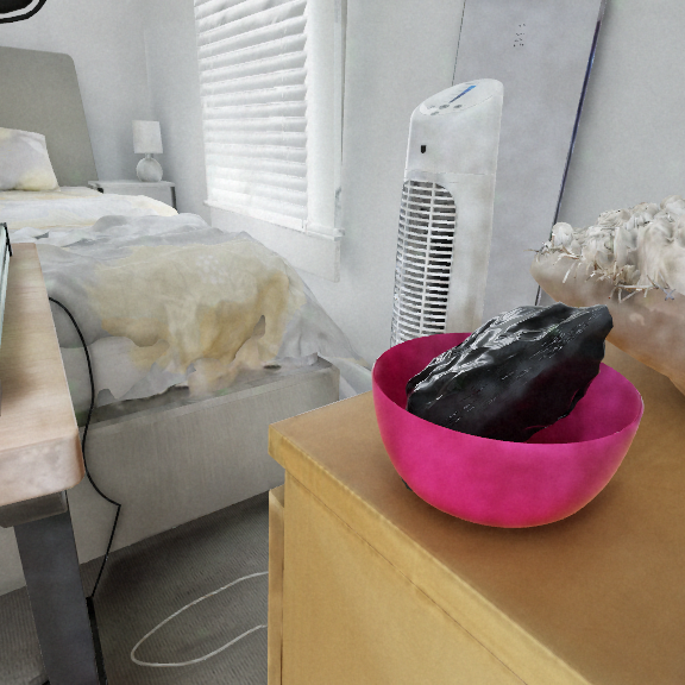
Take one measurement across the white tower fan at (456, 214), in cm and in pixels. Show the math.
True span ≈ 13.4 cm
Endpoints: (399, 210), (492, 217)
Span in pixels = √((492 - 399)² + (217 - 210)²) = 93 px
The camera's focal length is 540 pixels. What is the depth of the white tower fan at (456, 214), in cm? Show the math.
Depth = focal length × true span / span in pixels = 540 × 13.4 / 93 = 77.8 cm
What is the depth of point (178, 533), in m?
1.318
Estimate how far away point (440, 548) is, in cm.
21.8
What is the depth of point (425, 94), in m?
1.336
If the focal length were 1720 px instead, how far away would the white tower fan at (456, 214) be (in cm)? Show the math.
Depth = focal length × true span / span in pixels = 1720 × 13.4 / 93 = 247.8 cm
